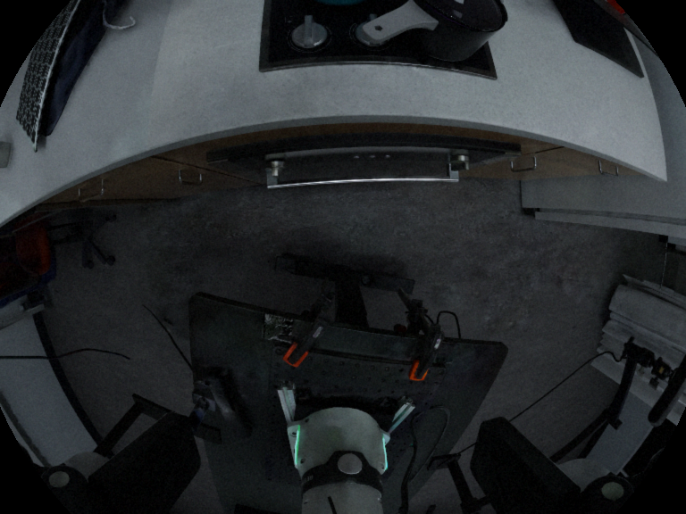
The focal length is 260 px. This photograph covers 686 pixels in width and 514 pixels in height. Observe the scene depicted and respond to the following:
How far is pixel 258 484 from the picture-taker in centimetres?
48.9

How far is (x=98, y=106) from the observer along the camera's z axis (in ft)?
0.74

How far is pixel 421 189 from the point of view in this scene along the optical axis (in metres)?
1.13

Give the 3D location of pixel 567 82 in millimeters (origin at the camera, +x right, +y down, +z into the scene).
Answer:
(370, -287, 237)

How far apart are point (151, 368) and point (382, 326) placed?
1.55 m

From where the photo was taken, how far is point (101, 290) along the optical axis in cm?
117.7

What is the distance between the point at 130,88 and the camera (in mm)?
227

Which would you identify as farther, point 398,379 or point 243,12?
point 398,379

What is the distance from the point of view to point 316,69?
9.47 inches

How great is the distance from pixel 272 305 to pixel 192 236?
0.54m

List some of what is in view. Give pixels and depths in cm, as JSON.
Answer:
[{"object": "cabinet door", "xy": [177, 178], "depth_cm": 55.5}, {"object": "oven door", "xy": [384, 177], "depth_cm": 55.0}, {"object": "black pot", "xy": [429, 37], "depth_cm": 19.4}, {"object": "office chair", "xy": [86, 234], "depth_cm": 98.4}]

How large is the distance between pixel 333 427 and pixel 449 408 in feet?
0.85

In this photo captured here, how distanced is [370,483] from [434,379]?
0.22m

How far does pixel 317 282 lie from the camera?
1.20m

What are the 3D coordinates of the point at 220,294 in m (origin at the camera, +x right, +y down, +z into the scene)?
(-0.623, 0.193, 1.199)

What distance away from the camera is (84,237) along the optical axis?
3.201ft

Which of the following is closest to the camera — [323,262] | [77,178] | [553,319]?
[77,178]

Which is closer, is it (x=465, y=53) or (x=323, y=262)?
(x=465, y=53)
